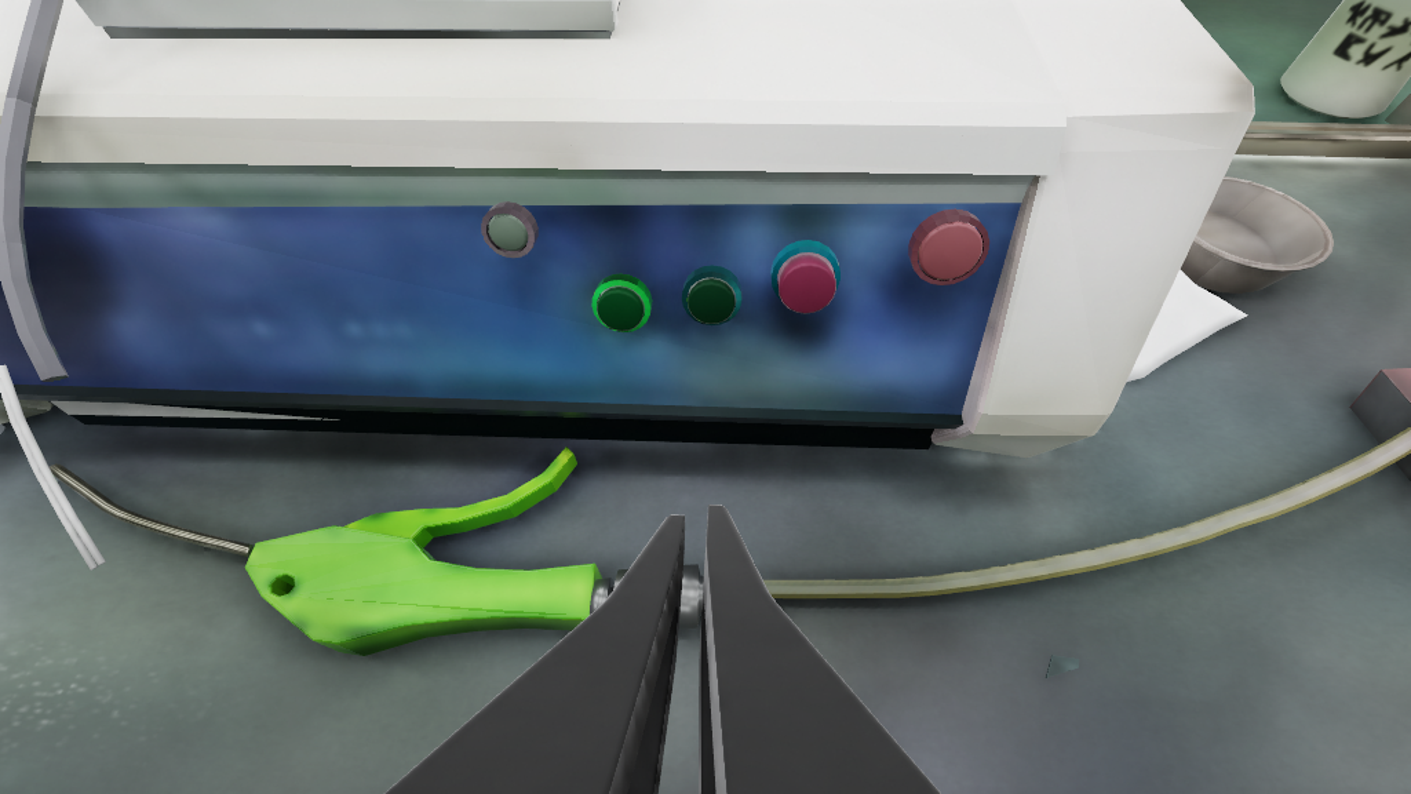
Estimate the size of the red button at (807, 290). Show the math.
True size: about 1.8 cm
Endpoints: (804, 252), (809, 312)
Size in the image = sqrt((809 - 804)^2 + (312 - 252)^2) = 60 px
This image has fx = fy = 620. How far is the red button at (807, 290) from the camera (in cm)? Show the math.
Distance = focal length * true size / size in the image = 620 * 1.8 / 60 = 18.6 cm
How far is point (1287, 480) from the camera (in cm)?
27.8
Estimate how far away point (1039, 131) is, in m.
0.166
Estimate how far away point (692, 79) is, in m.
0.175
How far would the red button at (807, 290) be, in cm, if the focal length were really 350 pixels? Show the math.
Distance = focal length * true size / size in the image = 350 * 1.8 / 60 = 10.5 cm
